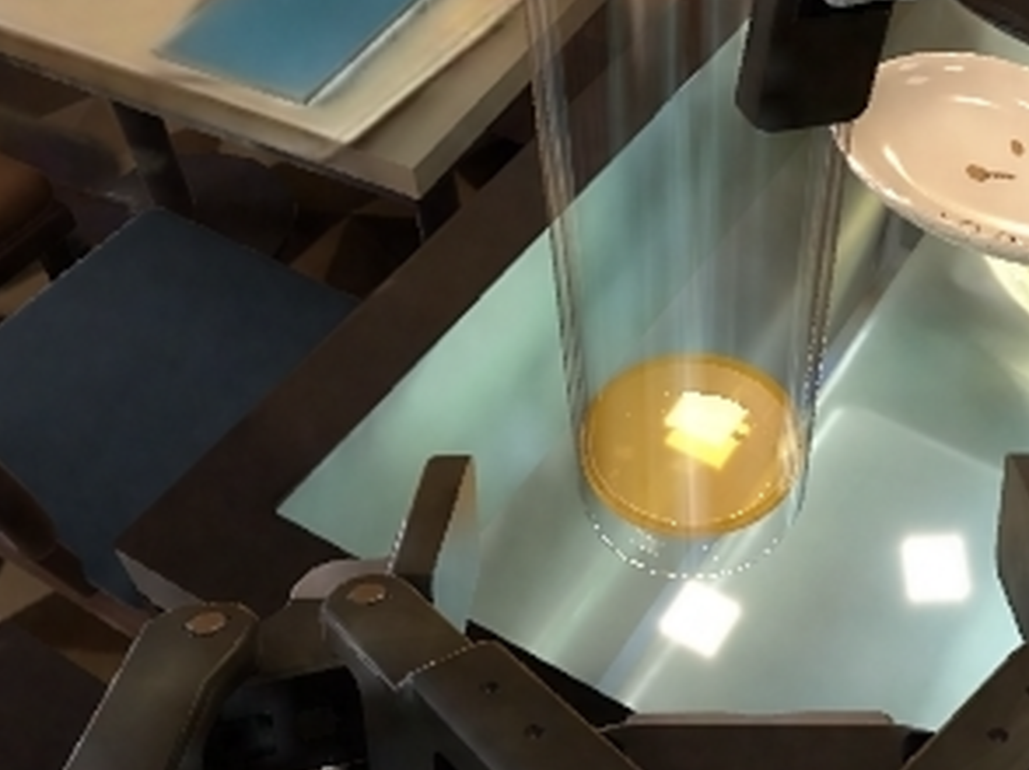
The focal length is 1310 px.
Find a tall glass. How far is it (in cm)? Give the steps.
Position in the image: (694, 278)
Edge pixels: (546, 209), (846, 174)
Span in the image = √((846 − 546)² + (209 − 174)²) = 302 px
Real span ≈ 5.7 cm
Distance = focal length × real span / span in the image = 1310 × 5.7 / 302 = 24.7 cm
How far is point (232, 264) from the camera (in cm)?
163.1
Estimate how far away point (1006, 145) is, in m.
0.630
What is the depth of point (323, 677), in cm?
15.8
